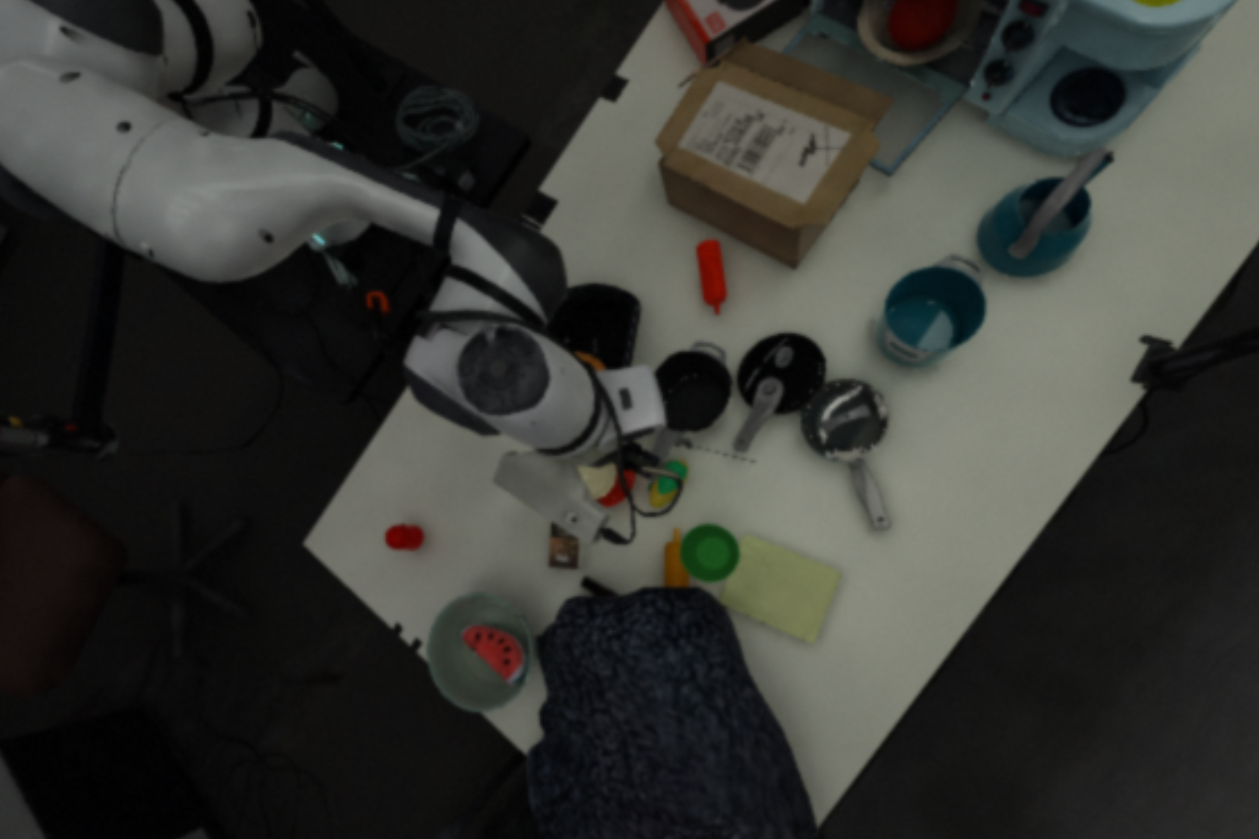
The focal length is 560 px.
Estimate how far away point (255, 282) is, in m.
1.13
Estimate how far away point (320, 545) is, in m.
1.02
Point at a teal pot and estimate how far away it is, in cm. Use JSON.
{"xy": [913, 325], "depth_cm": 78.9}
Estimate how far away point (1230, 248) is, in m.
0.70
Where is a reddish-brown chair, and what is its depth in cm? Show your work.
Position in the image: (28, 545)
Opposite edges: (26, 698), (65, 494)
Size in the image = √((65 − 26)² + (698 − 494)²) = 208 px
Physical size ≈ 54.1 cm
Depth = focal length × physical size / size in the image = 560 × 54.1 / 208 = 145.7 cm
